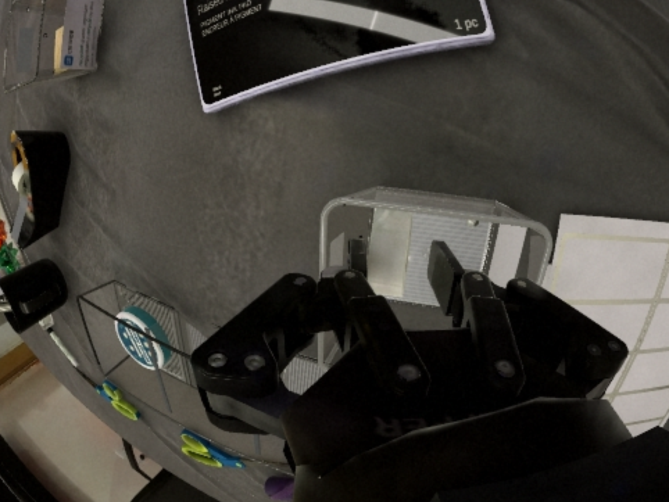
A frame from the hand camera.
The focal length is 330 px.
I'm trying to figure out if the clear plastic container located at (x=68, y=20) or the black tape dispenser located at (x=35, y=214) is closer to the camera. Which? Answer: The clear plastic container sits closer.
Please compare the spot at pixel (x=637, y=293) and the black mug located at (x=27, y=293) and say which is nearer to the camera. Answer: The spot at pixel (x=637, y=293), I think.
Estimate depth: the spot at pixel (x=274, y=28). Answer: Maybe 16.9cm.
